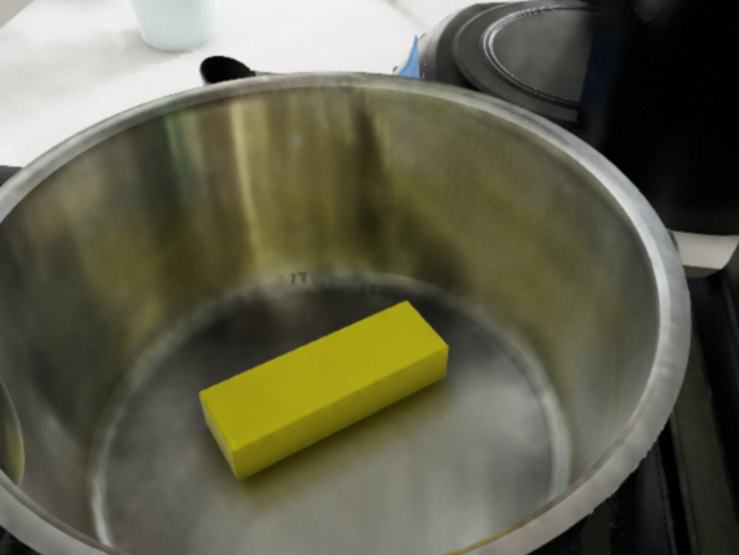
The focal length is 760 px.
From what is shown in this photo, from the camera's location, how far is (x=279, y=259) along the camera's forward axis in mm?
315

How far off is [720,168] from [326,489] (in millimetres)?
271

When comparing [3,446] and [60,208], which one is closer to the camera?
[3,446]

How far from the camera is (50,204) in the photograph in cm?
23.5

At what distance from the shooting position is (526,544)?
0.469 feet

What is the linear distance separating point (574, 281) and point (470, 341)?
0.05 metres

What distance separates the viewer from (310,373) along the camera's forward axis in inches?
10.32

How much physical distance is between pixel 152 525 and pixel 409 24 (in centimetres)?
46.7

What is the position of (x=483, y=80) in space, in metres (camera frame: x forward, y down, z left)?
(0.432, -0.113, -0.065)

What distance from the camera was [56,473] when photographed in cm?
23.4

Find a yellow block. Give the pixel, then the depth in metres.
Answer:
[271,401], 0.254 metres

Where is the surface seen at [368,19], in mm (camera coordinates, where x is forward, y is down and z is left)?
(609, -207, 0)

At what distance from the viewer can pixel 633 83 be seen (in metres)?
0.37

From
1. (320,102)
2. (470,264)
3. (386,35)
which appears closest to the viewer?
(320,102)

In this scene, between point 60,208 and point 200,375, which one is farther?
point 200,375

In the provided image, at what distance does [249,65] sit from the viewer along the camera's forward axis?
0.55 metres

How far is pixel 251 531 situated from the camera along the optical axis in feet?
0.79

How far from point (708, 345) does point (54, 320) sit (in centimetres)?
27.3
